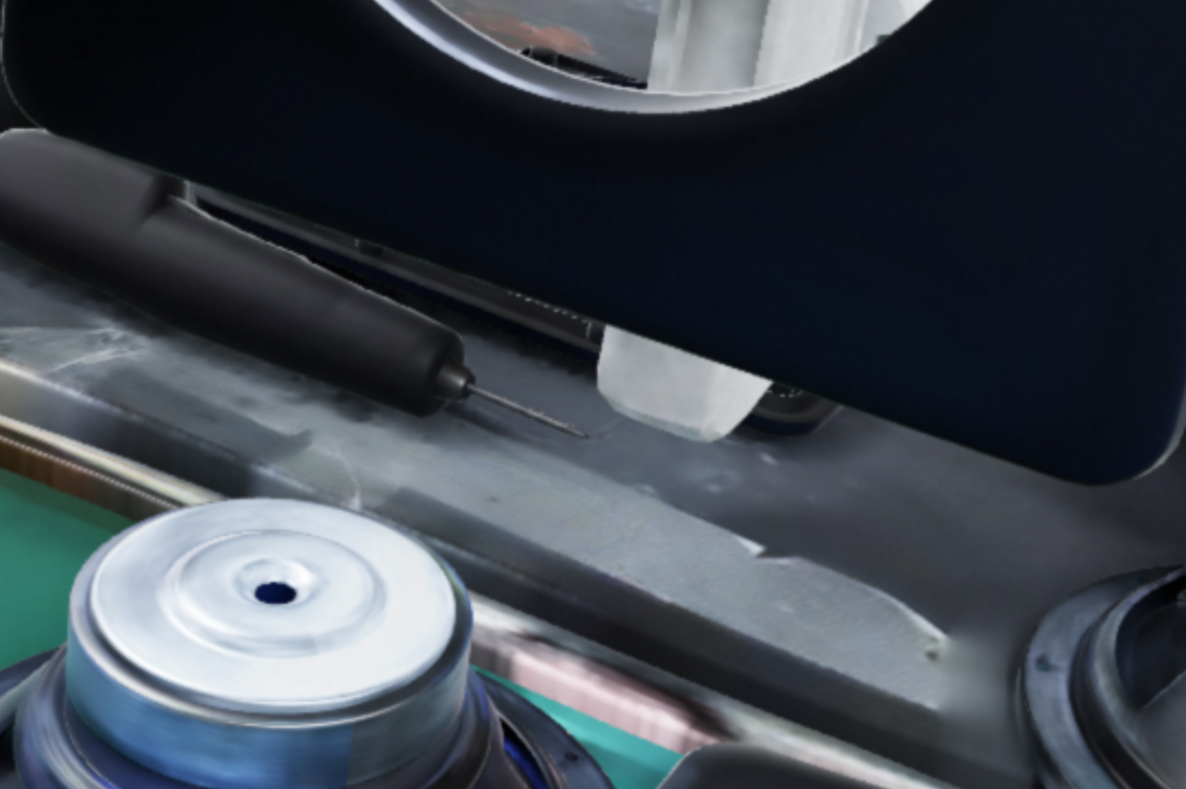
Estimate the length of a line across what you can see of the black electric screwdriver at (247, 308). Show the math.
Actual span ≈ 4.0 cm
Endpoints: (228, 348), (277, 246)
Apparent span = √((277 - 228)² + (348 - 246)²) = 113 px
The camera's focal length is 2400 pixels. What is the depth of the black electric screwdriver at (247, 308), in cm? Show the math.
Distance from the camera = focal length · actual span / apparent span = 2400 · 4.0 / 113 = 85.0 cm
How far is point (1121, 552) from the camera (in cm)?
82.4
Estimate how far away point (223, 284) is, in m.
0.84
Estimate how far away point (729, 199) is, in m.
0.47
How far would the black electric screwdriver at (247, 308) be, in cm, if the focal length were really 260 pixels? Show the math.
Distance from the camera = focal length · actual span / apparent span = 260 · 4.0 / 113 = 9.2 cm
